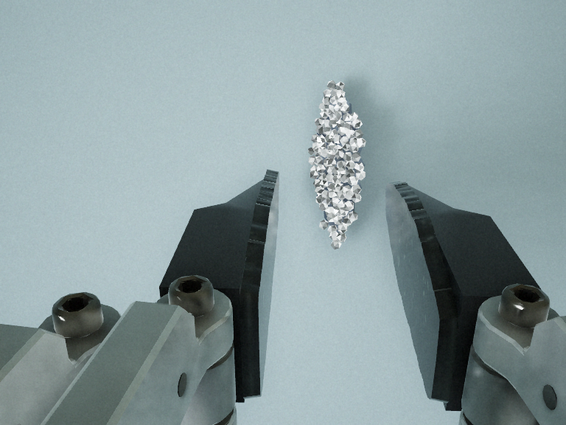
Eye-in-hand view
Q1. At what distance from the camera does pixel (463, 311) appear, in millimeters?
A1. 76

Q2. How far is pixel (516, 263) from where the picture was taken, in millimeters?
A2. 83

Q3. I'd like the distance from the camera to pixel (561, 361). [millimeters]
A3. 55

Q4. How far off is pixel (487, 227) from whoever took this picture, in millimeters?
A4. 94

